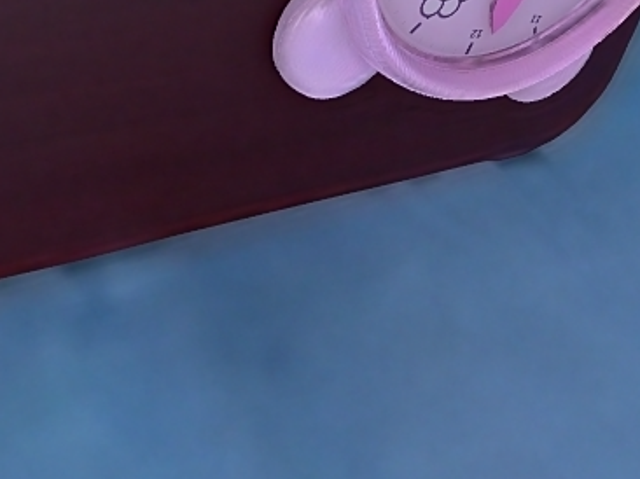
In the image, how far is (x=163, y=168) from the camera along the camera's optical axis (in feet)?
1.162

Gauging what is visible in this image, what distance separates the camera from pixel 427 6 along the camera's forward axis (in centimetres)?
34.3

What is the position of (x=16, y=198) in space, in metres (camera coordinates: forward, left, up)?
(0.330, 0.105, 0.014)

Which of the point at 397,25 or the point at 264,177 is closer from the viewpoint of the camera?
the point at 397,25

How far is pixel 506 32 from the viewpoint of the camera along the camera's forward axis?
1.235 ft

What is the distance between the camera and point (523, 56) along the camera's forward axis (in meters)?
0.384

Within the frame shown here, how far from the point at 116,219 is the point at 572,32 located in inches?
8.07

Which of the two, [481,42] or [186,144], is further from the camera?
[481,42]

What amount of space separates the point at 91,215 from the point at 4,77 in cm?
7.5

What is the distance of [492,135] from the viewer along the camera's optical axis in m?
0.446

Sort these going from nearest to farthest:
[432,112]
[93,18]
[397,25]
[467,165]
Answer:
1. [93,18]
2. [397,25]
3. [432,112]
4. [467,165]

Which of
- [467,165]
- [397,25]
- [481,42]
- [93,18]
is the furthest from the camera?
[467,165]

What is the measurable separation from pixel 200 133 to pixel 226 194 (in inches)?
1.57

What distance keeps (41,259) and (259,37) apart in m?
0.120

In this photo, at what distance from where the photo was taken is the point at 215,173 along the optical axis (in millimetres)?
370

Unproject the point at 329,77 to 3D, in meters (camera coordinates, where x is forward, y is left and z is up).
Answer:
(0.344, -0.004, 0.061)

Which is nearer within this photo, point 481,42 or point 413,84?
point 413,84

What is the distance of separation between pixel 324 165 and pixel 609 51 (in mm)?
159

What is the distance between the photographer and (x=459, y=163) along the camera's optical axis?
1.475 ft

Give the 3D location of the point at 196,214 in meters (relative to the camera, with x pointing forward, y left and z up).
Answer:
(0.383, 0.050, 0.011)

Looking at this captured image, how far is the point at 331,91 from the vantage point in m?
0.352

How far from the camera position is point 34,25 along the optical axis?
28.3 cm

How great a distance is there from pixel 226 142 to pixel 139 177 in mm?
36
